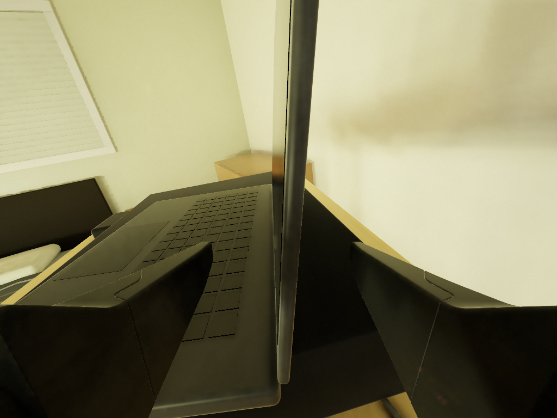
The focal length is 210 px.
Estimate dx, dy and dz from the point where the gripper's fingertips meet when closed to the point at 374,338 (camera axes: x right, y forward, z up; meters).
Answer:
(0.061, 0.032, -0.062)

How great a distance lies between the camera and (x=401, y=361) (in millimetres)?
67

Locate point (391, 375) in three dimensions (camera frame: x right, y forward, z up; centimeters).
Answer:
(8.3, 15.7, -12.3)

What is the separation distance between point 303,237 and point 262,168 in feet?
4.19

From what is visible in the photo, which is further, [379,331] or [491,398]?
[379,331]

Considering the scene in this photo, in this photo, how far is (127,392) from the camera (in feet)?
0.18

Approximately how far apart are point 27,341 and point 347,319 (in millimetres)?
146

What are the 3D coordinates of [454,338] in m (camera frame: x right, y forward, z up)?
(0.041, 0.049, -0.030)

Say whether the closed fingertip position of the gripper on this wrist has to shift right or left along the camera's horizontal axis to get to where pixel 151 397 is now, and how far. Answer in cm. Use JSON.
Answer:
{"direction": "left", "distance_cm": 3.9}

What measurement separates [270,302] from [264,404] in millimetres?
52

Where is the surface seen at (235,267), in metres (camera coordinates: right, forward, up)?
(-0.037, 0.183, -0.050)

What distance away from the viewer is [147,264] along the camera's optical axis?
0.682ft

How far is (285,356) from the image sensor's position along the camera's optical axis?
0.09 metres

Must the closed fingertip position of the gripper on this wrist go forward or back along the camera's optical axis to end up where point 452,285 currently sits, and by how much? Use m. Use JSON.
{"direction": "back", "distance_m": 0.045}

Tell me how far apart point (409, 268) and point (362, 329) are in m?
0.08

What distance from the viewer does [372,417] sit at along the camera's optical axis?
161mm

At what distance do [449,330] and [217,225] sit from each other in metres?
0.25

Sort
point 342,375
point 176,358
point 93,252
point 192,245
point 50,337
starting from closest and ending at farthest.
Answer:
point 50,337
point 176,358
point 342,375
point 192,245
point 93,252

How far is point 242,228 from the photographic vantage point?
249 mm

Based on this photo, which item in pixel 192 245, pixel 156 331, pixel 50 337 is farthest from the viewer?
pixel 192 245

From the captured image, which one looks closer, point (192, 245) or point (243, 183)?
point (192, 245)

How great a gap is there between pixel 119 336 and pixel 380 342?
14.9 centimetres

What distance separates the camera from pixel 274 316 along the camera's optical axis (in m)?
0.14

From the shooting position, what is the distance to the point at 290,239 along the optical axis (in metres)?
0.07

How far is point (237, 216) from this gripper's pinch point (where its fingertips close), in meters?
0.19

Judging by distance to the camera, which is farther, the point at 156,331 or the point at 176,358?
the point at 176,358

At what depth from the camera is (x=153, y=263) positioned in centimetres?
20.9
